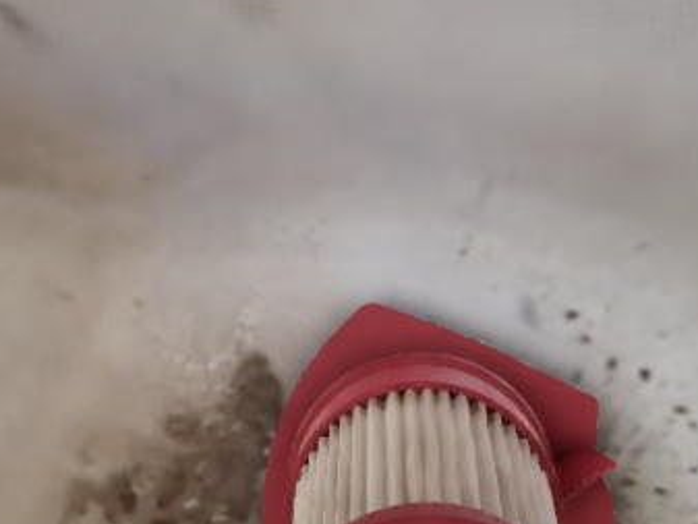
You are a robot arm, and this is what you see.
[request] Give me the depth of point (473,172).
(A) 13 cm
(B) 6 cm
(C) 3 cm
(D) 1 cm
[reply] A
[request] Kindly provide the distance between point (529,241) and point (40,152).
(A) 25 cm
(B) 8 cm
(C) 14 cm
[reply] C
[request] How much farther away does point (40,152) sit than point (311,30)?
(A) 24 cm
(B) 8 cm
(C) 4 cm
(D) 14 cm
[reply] C
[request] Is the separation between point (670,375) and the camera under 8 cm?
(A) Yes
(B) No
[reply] B
